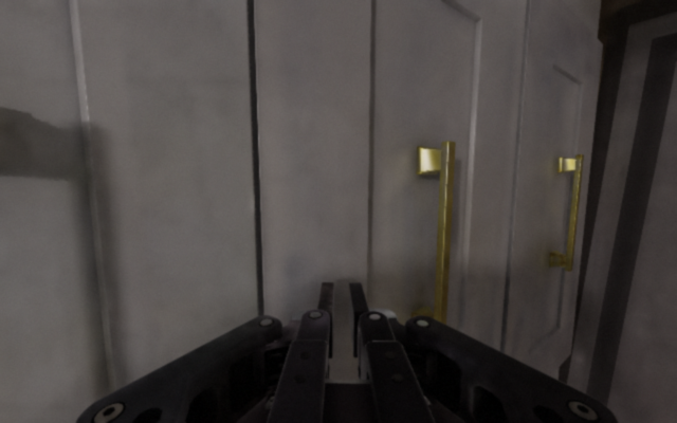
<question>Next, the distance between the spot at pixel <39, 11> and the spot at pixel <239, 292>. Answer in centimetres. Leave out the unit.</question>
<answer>12.6</answer>
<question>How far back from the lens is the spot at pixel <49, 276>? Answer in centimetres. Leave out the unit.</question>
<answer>9.7</answer>
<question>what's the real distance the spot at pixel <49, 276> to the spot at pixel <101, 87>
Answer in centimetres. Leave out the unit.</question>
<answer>7.1</answer>
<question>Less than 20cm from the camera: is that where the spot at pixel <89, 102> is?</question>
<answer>Yes</answer>
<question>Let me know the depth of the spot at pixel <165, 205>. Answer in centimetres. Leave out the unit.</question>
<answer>11.1</answer>
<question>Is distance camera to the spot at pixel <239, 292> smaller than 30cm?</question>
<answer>Yes</answer>
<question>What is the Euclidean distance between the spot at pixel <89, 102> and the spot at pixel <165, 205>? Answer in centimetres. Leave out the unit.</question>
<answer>4.3</answer>
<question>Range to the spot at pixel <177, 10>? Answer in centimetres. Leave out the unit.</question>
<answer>10.8</answer>
